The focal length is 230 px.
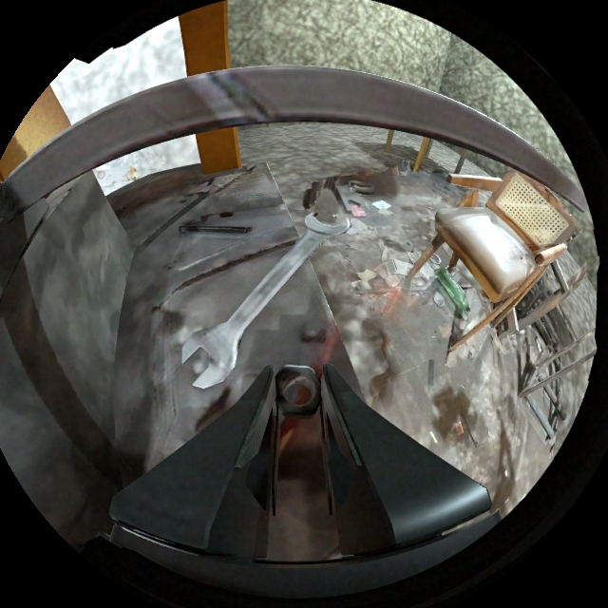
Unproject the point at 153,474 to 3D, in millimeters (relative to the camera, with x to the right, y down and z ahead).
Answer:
(-30, 34, 30)

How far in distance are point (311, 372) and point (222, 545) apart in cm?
7.2

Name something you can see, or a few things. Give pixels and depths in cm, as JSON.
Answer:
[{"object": "open-end wrench", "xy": [218, 347], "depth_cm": 13.4}, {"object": "small steel nut", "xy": [310, 376], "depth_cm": 9.0}, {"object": "wooden cane chair", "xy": [532, 227], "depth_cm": 65.0}, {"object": "dark metal pin", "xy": [214, 229], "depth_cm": 18.9}, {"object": "green bottle", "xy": [454, 288], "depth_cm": 110.5}]

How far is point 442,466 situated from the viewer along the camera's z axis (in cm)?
3.2

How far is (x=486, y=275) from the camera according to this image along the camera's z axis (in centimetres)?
65.5

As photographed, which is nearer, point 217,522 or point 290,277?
point 217,522

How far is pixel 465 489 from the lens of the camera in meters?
0.025

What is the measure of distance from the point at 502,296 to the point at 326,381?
0.917 metres

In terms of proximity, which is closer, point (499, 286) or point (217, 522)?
point (217, 522)

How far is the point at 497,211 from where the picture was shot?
804 mm

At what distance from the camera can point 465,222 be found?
0.776 metres

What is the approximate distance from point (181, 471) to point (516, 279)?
1016 mm

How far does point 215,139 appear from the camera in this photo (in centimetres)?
22.7

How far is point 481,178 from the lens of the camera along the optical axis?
713 mm

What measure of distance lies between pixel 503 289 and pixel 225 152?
0.903m

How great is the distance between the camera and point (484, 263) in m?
0.674

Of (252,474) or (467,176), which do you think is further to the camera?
(467,176)

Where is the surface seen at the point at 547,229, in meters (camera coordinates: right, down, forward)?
(1.082, -0.331, 0.577)
